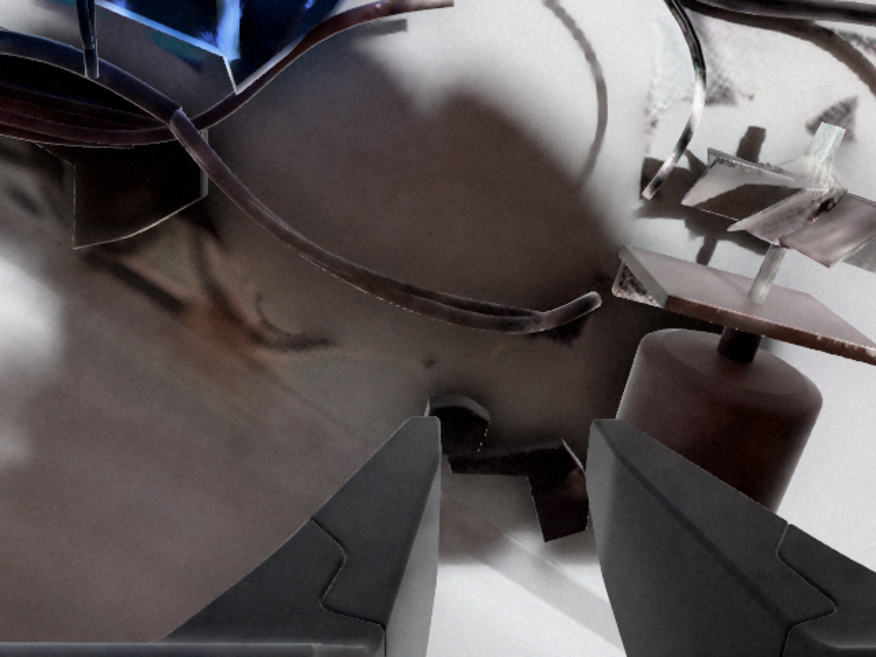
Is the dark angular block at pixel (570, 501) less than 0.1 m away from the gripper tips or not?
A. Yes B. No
A.
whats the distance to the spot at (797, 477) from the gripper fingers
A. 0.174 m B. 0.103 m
B.
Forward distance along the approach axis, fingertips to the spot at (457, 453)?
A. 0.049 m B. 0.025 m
A.
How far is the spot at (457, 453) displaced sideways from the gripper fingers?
left 0.006 m
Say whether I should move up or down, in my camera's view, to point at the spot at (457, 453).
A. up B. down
B.
